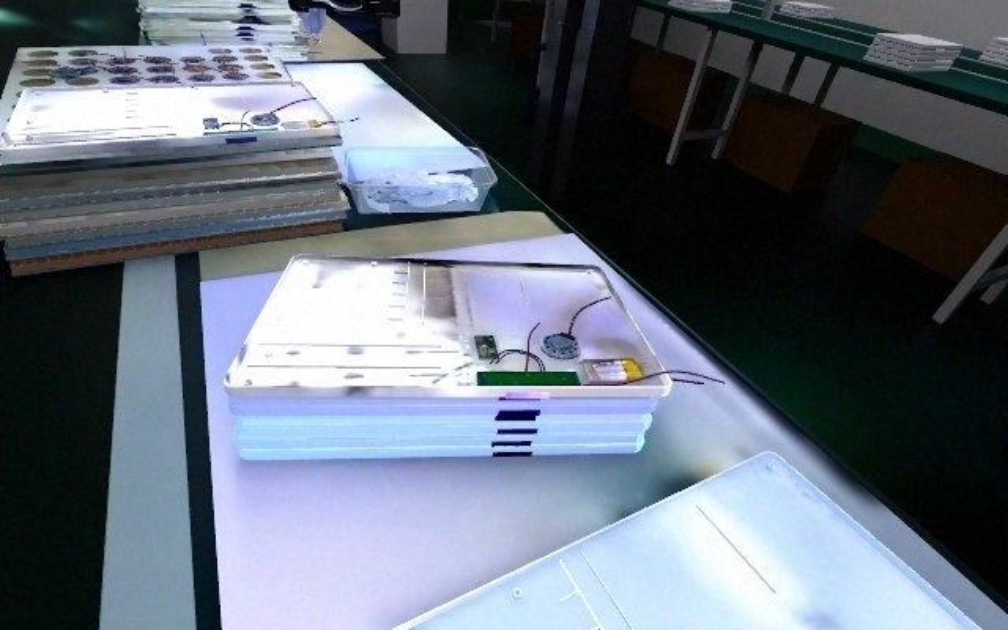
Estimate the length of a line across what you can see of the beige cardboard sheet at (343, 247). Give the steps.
Actual span ≈ 39.5 cm
Opposite edges: (200, 266), (550, 220)
Apparent span = √((550 - 200)² + (266 - 220)²) = 353 px
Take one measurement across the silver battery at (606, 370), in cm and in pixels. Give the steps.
Actual span ≈ 4.0 cm
Opposite edges: (582, 370), (639, 370)
Apparent span = 639 - 582 = 57 px
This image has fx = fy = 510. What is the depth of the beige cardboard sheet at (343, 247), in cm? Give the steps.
Depth = focal length × actual span / apparent span = 510 × 39.5 / 353 = 57.1 cm
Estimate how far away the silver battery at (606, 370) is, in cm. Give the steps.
Depth = focal length × actual span / apparent span = 510 × 4.0 / 57 = 35.8 cm
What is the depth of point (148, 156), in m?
0.470
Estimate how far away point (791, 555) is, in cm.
30.0
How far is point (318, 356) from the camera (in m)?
0.340
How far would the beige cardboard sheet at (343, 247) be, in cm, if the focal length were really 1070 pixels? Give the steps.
Depth = focal length × actual span / apparent span = 1070 × 39.5 / 353 = 119.7 cm
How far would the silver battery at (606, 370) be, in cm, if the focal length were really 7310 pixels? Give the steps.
Depth = focal length × actual span / apparent span = 7310 × 4.0 / 57 = 513.0 cm
